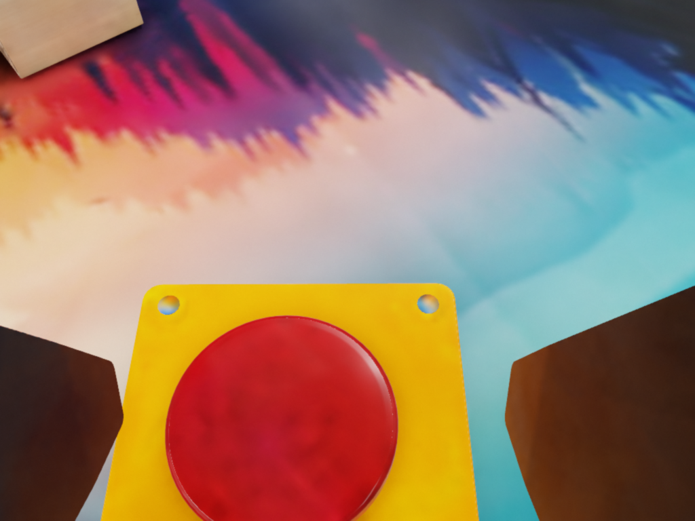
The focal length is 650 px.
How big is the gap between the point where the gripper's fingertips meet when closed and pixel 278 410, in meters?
0.01

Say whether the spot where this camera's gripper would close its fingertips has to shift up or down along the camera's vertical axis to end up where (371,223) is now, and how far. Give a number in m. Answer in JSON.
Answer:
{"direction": "up", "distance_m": 0.034}

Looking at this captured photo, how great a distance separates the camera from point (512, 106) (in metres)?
0.27

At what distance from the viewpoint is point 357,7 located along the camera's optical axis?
30.5 cm

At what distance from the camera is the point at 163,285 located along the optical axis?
14.9 centimetres

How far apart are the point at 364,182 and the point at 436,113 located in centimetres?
4.7

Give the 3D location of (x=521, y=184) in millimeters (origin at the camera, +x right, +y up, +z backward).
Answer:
(66, 29, -247)

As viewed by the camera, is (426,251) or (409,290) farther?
(426,251)

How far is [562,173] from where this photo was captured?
250 mm

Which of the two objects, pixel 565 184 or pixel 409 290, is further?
pixel 565 184

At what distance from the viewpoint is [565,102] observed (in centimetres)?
27.0

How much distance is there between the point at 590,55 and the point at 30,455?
279 mm

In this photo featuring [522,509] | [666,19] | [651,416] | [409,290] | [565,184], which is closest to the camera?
[651,416]

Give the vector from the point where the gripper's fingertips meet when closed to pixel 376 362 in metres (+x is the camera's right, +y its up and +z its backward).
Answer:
(0.010, 0.002, -0.013)

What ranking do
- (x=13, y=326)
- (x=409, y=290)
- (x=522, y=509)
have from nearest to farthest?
(x=409, y=290)
(x=522, y=509)
(x=13, y=326)

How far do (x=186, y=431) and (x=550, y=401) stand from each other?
2.34 inches

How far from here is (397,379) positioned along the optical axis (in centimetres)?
13.7

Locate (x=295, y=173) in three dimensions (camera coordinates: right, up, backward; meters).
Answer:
(-0.020, 0.034, -0.251)

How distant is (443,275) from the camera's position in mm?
226

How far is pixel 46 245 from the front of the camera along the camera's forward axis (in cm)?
23.4

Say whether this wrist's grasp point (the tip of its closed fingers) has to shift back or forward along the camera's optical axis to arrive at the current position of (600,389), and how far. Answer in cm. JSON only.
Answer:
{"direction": "back", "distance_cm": 3.5}

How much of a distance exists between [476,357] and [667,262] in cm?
7.9

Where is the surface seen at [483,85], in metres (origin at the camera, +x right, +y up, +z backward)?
(0.058, 0.074, -0.276)

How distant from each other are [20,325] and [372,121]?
151 millimetres

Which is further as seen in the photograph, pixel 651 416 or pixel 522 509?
pixel 522 509

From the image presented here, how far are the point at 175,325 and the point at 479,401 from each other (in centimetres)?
10.2

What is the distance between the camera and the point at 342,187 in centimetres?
24.7
